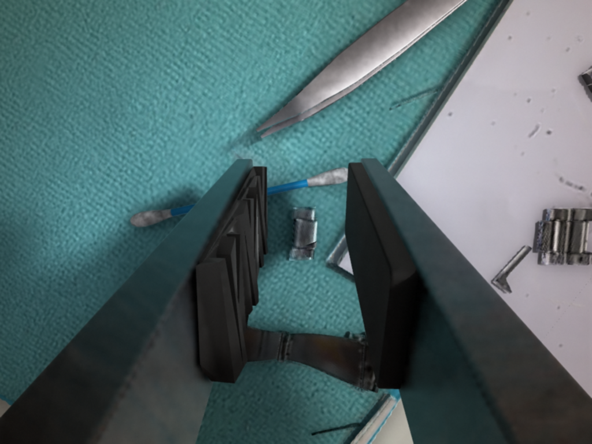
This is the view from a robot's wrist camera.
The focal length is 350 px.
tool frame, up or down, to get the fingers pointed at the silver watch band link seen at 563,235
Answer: down
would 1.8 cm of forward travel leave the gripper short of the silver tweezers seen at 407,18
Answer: Yes
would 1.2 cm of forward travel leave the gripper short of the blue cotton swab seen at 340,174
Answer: Yes
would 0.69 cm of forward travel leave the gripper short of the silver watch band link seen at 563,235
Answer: Yes
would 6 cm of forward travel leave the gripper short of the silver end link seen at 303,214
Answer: No
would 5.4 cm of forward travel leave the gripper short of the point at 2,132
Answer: No
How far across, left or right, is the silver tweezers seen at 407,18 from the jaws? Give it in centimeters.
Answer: right by 2.9
